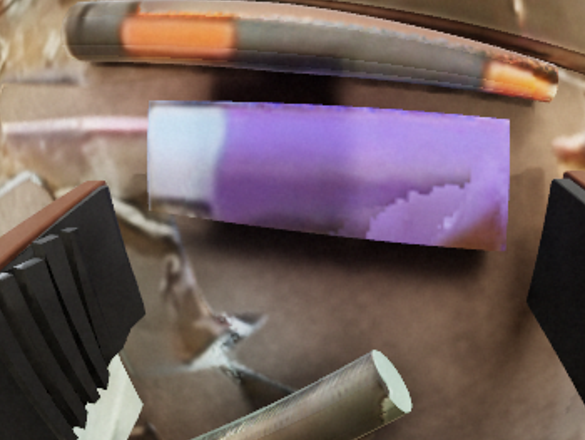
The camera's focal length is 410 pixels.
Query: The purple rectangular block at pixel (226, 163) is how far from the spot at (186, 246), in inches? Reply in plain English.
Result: The distance from the spot at (186, 246) to the purple rectangular block at pixel (226, 163) is 1.0 inches.
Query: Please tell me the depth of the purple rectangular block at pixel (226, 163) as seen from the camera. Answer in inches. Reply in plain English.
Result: The camera sees the purple rectangular block at pixel (226, 163) at a depth of 2.8 inches.
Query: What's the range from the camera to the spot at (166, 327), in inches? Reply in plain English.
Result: The camera's distance to the spot at (166, 327) comes out to 3.7 inches.
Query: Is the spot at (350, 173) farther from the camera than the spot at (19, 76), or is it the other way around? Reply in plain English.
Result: Comparing the spot at (350, 173) with the spot at (19, 76), the object at greater depth is the spot at (19, 76).
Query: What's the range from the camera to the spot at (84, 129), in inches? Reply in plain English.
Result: Measured from the camera, the spot at (84, 129) is 3.6 inches away.
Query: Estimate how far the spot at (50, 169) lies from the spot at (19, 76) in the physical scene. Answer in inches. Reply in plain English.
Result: Going straight from the spot at (19, 76) to the spot at (50, 169) covers 1.2 inches.
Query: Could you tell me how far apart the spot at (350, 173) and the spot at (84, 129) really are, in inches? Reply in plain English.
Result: From the spot at (350, 173) to the spot at (84, 129) it is 2.7 inches.
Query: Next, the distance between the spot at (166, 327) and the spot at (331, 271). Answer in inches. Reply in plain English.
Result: Measured point to point, the spot at (166, 327) and the spot at (331, 271) are 1.7 inches apart.
